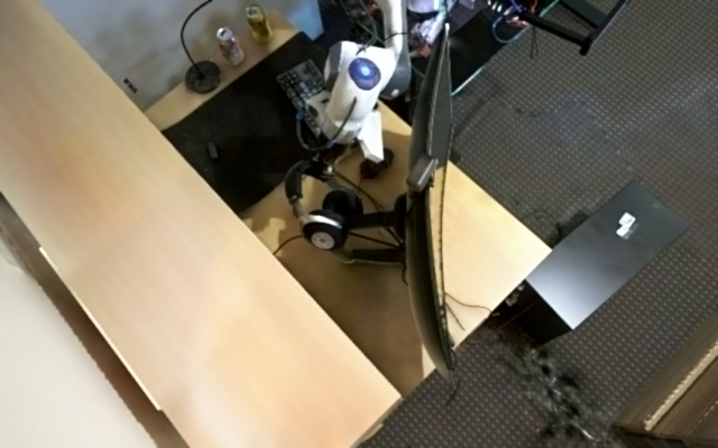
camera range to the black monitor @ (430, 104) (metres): 1.1
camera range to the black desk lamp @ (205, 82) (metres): 1.8
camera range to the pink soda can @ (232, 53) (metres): 1.8
